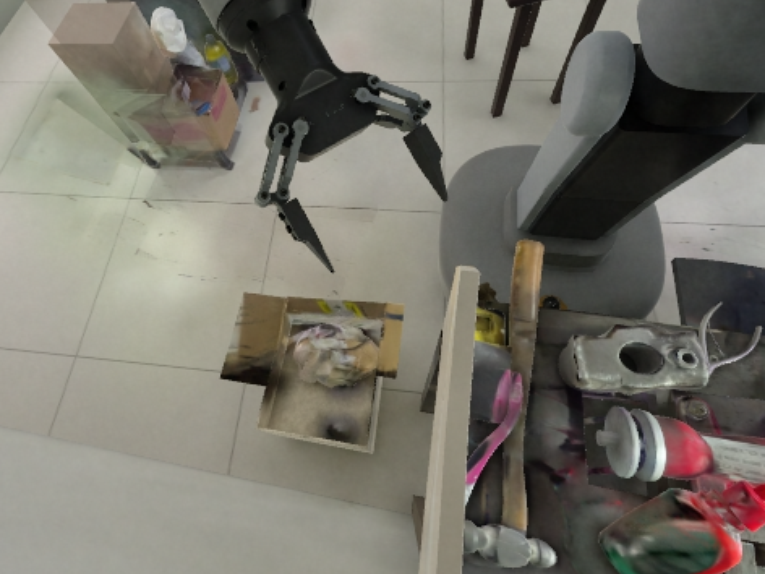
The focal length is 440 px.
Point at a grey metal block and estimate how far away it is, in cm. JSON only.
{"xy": [639, 354], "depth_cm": 43.2}
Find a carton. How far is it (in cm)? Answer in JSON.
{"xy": [331, 388], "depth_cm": 115.4}
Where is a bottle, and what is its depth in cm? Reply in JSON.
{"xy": [673, 526], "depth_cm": 34.9}
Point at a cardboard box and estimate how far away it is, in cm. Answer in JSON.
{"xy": [201, 85], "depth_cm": 156.9}
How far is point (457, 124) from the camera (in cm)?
168.7
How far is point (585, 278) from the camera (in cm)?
108.0
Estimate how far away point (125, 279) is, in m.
1.551
